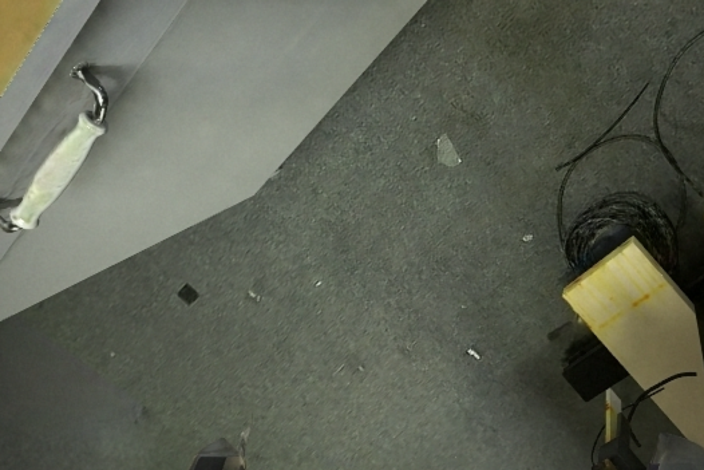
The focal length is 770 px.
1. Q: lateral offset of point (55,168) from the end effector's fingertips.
Estimate: 0.240 metres to the left.
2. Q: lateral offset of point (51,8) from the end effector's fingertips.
Estimate: 0.182 metres to the left.
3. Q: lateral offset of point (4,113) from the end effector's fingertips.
Estimate: 0.226 metres to the left.
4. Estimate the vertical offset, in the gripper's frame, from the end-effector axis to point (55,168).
It's 0.064 metres down in the gripper's frame.
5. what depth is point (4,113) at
Maybe 0.404 metres.
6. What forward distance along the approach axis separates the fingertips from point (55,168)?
0.363 metres ahead.
